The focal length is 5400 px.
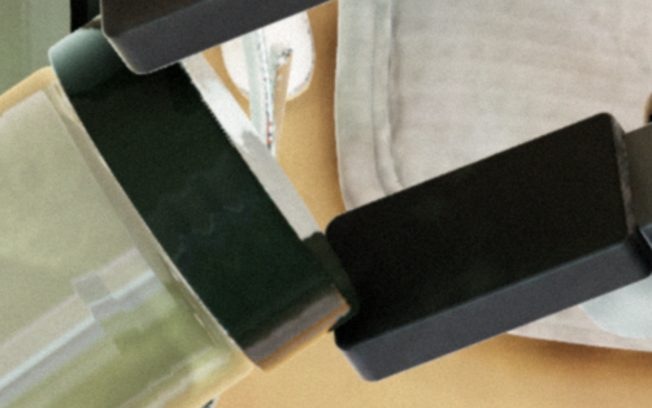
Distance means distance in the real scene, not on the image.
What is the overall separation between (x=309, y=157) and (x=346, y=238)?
0.701 ft

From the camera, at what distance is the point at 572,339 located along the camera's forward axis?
820 millimetres

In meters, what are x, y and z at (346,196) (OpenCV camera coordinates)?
(0.003, -0.001, 0.827)

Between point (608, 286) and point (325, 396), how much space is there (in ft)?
0.699

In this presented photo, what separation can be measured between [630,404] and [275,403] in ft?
0.177

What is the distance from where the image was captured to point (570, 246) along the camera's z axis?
2.002 feet

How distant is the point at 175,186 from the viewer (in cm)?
59.0

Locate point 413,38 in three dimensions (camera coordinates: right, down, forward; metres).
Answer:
(0.014, -0.026, 0.838)

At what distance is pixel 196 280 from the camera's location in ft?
1.942

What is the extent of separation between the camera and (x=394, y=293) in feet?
2.028

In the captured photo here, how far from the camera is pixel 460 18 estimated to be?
838 mm

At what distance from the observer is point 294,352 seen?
0.607 m

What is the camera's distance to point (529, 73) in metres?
0.833

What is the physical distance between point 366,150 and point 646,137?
213mm

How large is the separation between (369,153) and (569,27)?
3.8 centimetres

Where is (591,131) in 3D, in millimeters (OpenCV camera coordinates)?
(31, -8, 620)

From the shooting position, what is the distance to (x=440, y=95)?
832mm
